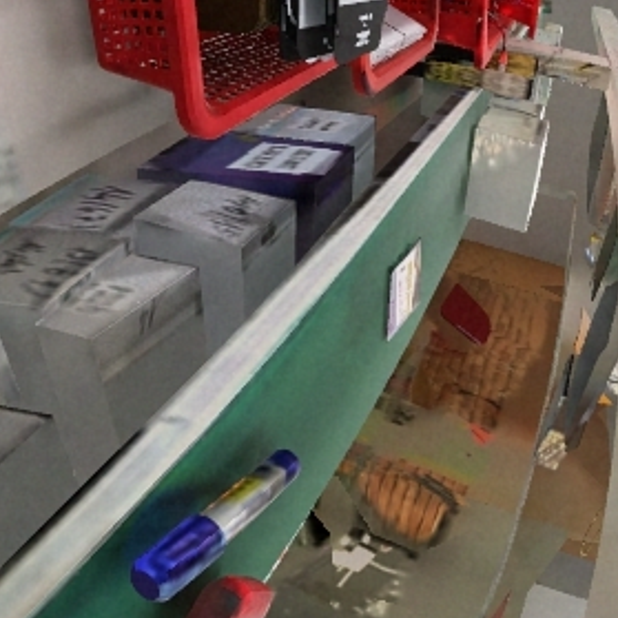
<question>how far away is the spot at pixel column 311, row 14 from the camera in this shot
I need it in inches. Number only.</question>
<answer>9.4</answer>
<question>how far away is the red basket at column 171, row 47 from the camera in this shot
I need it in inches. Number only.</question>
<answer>7.7</answer>
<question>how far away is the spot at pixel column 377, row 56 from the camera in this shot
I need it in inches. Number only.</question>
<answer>14.8</answer>
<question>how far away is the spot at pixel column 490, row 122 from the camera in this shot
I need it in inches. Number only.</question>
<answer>20.5</answer>
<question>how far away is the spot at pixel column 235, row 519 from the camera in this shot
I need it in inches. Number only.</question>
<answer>6.7</answer>
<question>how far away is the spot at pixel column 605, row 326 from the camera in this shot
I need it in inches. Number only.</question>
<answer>21.7</answer>
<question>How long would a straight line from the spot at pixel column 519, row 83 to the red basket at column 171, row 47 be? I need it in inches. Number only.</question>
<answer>15.2</answer>
